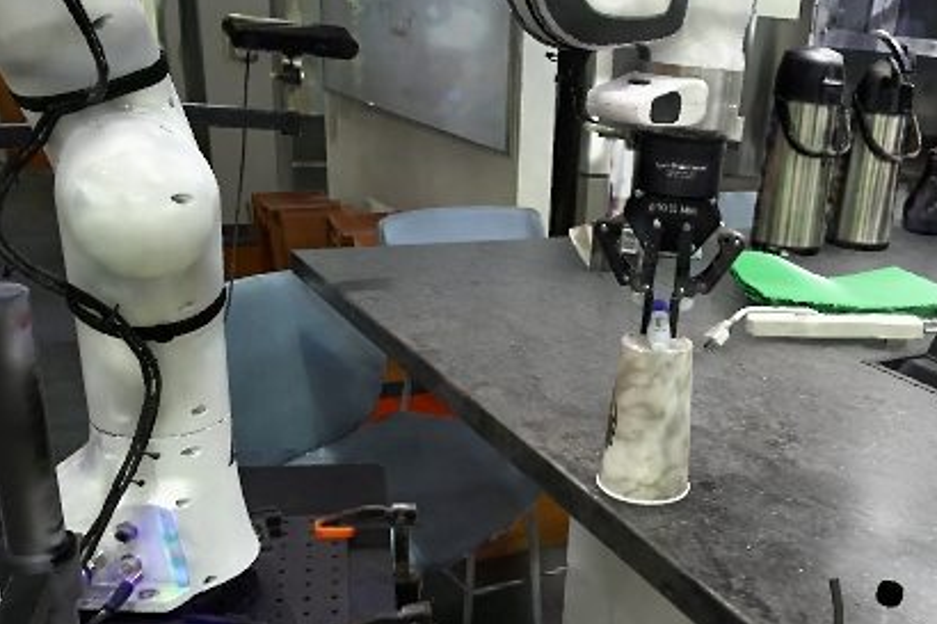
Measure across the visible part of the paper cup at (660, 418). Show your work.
Physical size ~ 7.6 cm
Edges: (608, 413), (689, 422)
Size in pixels = sqrt((689 - 608)**2 + (422 - 413)**2) = 81 px
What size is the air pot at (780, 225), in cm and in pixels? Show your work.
Physical size ~ 38.2 cm
Edges: (789, 255), (822, 48)
Size in pixels = sqrt((822 - 789)**2 + (255 - 48)**2) = 210 px
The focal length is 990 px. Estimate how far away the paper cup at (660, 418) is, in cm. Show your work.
Depth = focal length * physical size / size in pixels = 990 * 7.6 / 81 = 92.9 cm
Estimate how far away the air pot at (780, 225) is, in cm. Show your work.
Depth = focal length * physical size / size in pixels = 990 * 38.2 / 210 = 180.1 cm
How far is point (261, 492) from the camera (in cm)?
113.8
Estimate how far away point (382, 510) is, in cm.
103.8
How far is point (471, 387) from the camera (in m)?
1.17
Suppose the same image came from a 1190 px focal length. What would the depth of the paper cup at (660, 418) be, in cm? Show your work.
Depth = focal length * physical size / size in pixels = 1190 * 7.6 / 81 = 111.7 cm
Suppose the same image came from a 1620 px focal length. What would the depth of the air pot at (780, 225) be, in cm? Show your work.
Depth = focal length * physical size / size in pixels = 1620 * 38.2 / 210 = 294.7 cm
